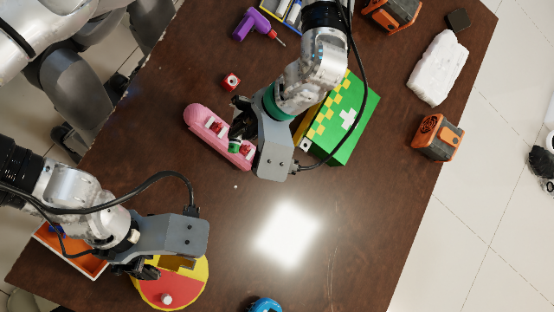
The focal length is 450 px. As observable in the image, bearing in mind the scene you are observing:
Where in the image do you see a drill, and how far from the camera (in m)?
(257, 23), 0.913 m

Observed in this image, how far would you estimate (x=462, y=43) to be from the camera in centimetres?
119.5

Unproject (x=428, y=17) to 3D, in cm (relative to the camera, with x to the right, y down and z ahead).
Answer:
(38.6, -35.1, 115.0)

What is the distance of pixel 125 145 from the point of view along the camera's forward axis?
2.657 feet

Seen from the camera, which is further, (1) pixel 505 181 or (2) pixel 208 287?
(1) pixel 505 181

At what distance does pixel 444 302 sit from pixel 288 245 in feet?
4.725

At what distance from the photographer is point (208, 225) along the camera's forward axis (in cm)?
58.5

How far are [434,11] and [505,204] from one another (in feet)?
4.894

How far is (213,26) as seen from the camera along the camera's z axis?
89.8 centimetres

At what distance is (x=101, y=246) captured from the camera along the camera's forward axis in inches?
21.05

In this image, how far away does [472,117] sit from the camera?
2.232 meters

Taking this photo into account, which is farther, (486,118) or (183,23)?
(486,118)

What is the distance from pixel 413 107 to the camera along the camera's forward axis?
43.55 inches

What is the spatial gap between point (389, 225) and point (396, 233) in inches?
1.15

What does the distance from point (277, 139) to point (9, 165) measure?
12.83 inches

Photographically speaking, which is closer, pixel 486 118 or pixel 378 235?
pixel 378 235

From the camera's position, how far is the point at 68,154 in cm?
139.8

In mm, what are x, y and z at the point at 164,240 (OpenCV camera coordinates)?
(-138, 104, 556)
